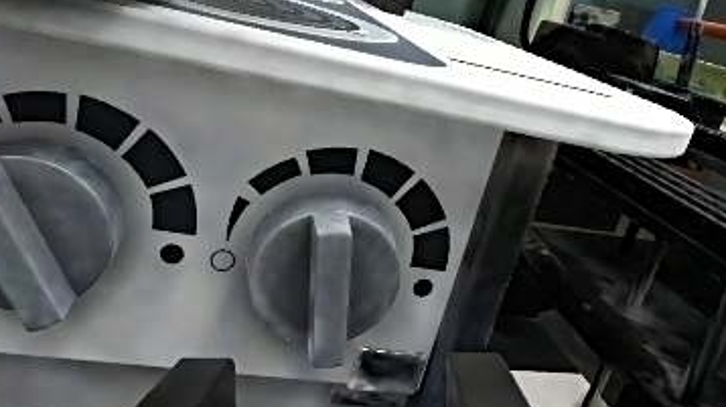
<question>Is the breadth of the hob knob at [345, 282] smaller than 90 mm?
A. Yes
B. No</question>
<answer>A</answer>
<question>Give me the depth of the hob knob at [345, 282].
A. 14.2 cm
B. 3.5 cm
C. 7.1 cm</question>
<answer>A</answer>
